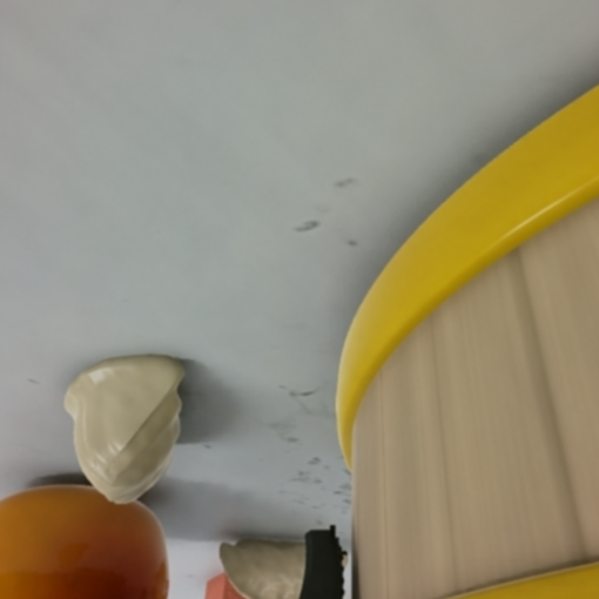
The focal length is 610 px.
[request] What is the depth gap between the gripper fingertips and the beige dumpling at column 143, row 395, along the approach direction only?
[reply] The beige dumpling at column 143, row 395 lies ahead of the gripper tips, along the gripper axis, by 42 mm.
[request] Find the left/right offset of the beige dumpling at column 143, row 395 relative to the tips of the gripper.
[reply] Lining my fingers up with the beige dumpling at column 143, row 395 takes a sideways move of 52 mm to the left.
